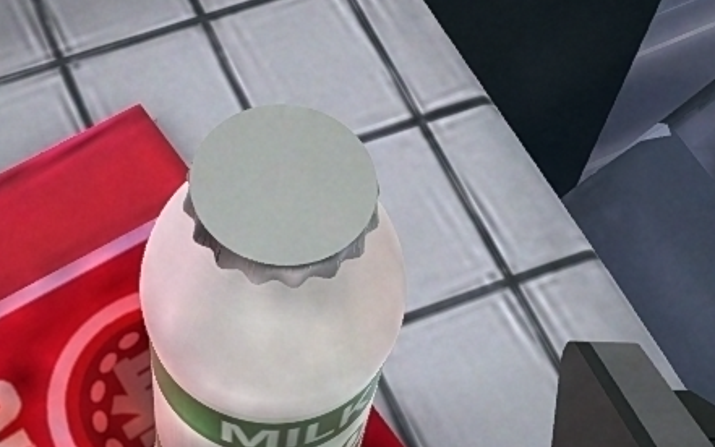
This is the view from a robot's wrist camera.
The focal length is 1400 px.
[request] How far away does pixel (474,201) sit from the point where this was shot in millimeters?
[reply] roughly 331 mm
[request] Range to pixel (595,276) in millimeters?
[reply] roughly 325 mm
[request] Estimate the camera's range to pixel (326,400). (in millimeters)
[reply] roughly 197 mm
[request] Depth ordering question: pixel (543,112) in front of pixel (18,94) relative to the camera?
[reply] no
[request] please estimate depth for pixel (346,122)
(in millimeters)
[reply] roughly 338 mm
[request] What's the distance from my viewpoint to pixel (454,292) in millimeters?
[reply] roughly 319 mm
